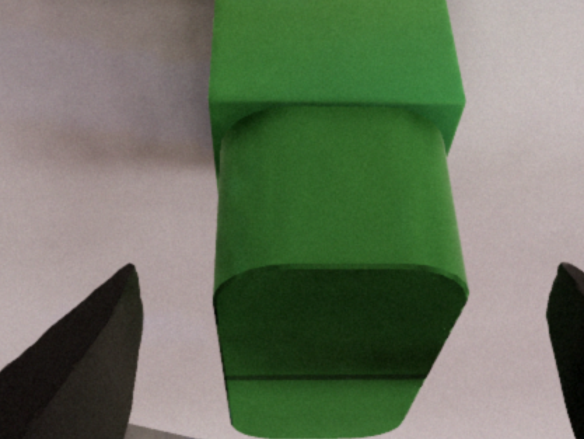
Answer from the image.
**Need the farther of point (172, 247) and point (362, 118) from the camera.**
point (172, 247)

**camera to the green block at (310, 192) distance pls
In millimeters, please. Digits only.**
72

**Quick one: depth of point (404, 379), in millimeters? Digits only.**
94

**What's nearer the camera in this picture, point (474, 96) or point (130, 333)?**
point (130, 333)

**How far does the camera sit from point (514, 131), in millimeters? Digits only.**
141

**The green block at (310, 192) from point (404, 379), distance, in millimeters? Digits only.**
35

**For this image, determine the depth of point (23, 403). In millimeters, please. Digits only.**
70

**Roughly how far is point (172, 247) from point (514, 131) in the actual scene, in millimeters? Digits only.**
87

